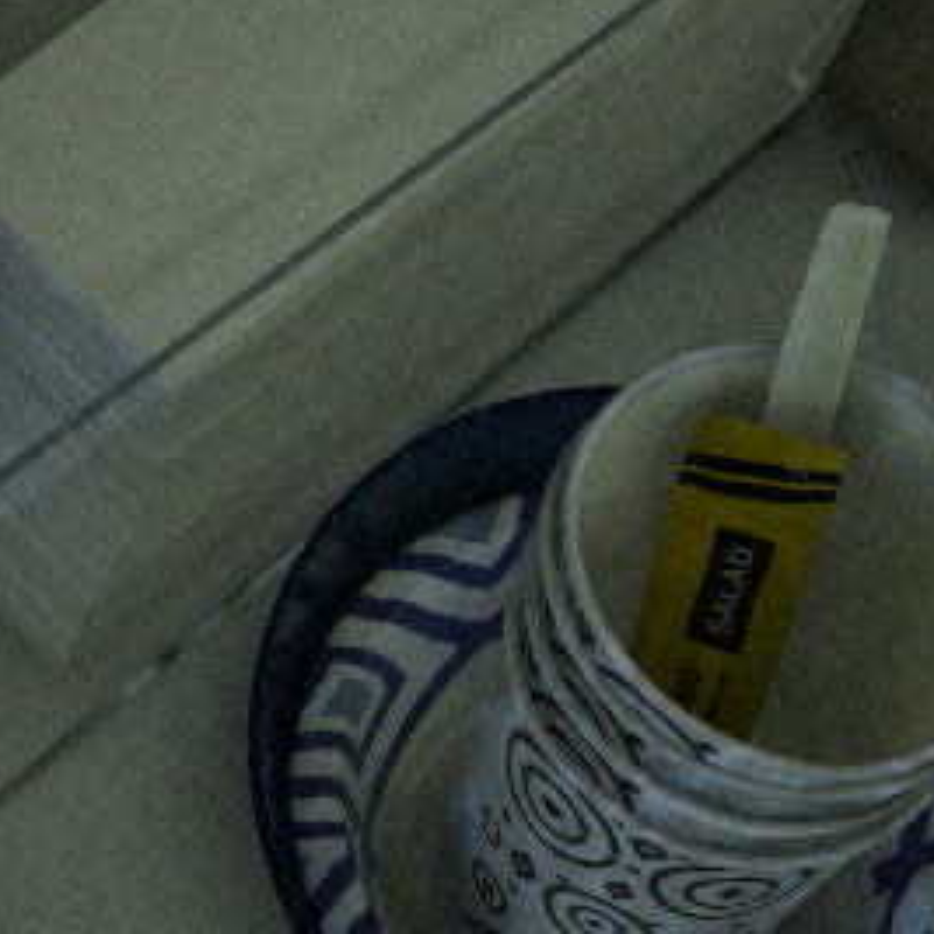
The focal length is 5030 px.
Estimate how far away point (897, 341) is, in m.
1.133
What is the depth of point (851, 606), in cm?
95.5
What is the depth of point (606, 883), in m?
0.922
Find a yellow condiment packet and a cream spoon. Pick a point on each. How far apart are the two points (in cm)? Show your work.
Yellow condiment packet: pixel (760, 501), depth ≈ 91.3 cm
Cream spoon: pixel (809, 376), depth ≈ 91.4 cm
Difference in the image plane ≈ 2.4 cm
Depth difference = 91.4 − 91.3 = 0.1 cm
Straight-line distance = √(difference in the image plane² + depth difference²) = √(2.4² + 0.1²) = 2.4 cm
